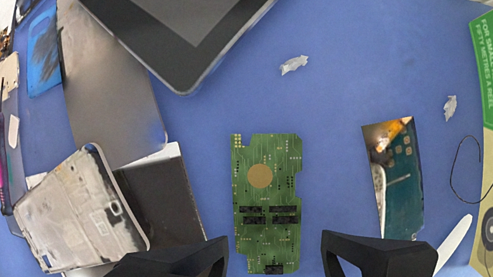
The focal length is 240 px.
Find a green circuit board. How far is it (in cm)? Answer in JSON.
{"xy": [260, 183], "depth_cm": 14.2}
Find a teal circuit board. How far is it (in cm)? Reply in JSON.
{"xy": [405, 178], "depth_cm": 14.3}
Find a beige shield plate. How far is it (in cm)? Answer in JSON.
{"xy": [12, 79], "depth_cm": 13.0}
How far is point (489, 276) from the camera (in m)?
0.119
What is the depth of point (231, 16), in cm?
12.0
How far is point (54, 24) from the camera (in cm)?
13.1
